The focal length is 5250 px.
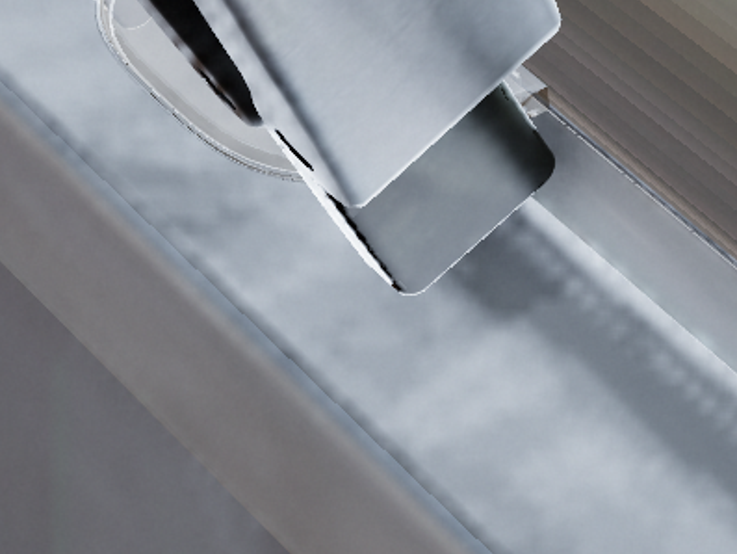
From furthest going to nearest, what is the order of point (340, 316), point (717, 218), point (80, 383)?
point (80, 383) → point (340, 316) → point (717, 218)

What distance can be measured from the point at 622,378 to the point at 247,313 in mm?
43

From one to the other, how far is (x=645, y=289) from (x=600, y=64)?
24 mm

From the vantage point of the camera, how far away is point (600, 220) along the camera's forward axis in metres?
0.543

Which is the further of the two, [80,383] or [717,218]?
[80,383]

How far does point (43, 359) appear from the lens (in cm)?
73.1

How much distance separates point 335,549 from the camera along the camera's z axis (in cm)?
57.5

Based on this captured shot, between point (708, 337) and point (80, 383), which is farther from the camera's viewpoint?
point (80, 383)

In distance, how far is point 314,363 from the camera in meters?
0.570

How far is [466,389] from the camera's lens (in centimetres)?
56.6

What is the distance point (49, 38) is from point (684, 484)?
0.109 m

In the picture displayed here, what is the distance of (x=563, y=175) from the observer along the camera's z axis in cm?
54.7

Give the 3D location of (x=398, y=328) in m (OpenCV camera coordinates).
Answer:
(0.003, 0.006, 0.575)

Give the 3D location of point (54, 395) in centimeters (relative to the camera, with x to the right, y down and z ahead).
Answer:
(-4.4, 1.6, 73.1)

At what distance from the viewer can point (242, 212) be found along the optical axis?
59.2cm

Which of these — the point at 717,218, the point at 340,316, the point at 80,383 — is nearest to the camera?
the point at 717,218

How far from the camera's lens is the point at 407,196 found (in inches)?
20.99

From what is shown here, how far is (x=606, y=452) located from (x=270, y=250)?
51mm

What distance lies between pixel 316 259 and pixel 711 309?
68mm

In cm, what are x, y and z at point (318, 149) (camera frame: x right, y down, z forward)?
(-0.5, -1.2, 47.8)

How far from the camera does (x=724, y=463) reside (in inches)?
21.86

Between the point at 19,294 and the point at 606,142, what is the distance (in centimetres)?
20.7
